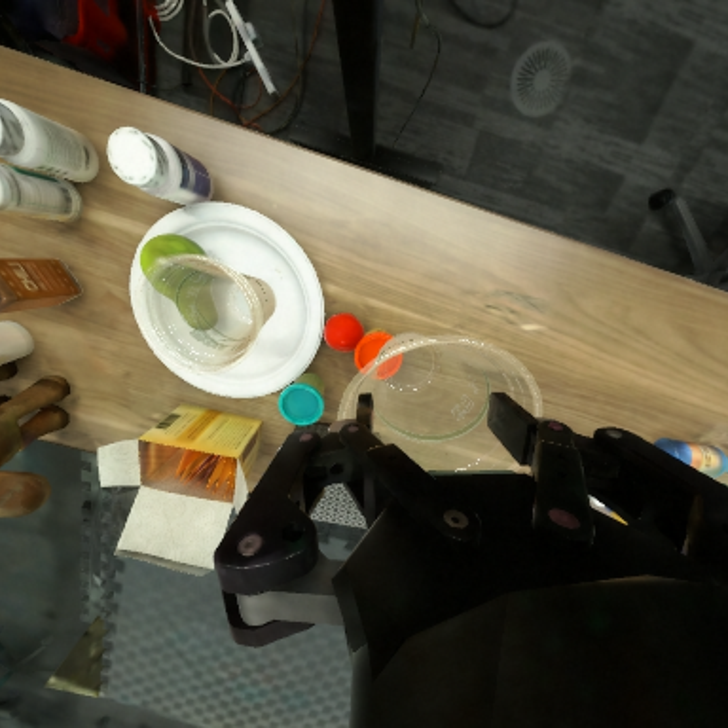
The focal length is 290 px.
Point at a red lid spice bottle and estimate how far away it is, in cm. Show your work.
Position in the image: (31, 289)
Opposite edges: (17, 258), (24, 310)
Span in the image = sqrt((24 - 17)^2 + (310 - 258)^2) = 52 px
Physical span: about 5.2 cm
Depth = focal length * physical span / span in the image = 290 * 5.2 / 52 = 29.0 cm
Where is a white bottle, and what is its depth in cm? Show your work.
Position in the image: (71, 148)
Opposite edges: (31, 168), (53, 120)
Span in the image = sqrt((53 - 31)^2 + (168 - 120)^2) = 53 px
Physical span: about 4.9 cm
Depth = focal length * physical span / span in the image = 290 * 4.9 / 53 = 26.8 cm
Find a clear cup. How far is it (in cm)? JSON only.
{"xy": [186, 323], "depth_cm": 27.2}
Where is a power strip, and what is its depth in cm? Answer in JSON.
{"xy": [251, 40], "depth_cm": 106.0}
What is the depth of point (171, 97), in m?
1.156
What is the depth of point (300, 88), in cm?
109.0
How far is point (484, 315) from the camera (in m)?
0.346
